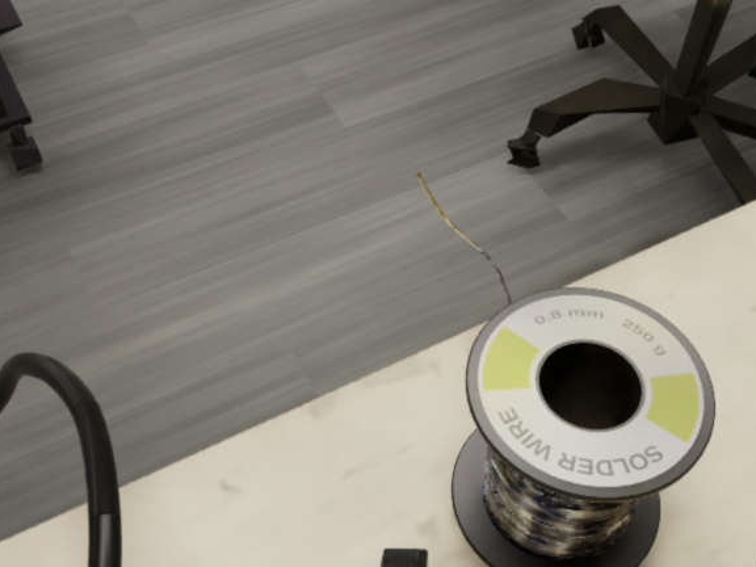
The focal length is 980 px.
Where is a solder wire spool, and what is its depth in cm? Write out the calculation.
Location: (553, 416)
Edges: (465, 376), (696, 351)
Apparent span = sqrt((696 - 465)^2 + (376 - 351)^2) = 232 px
True span ≈ 5.3 cm
Depth = focal length * true span / apparent span = 980 * 5.3 / 232 = 22.4 cm
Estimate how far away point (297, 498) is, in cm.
25.7
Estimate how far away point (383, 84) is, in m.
1.76
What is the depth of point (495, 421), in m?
0.21
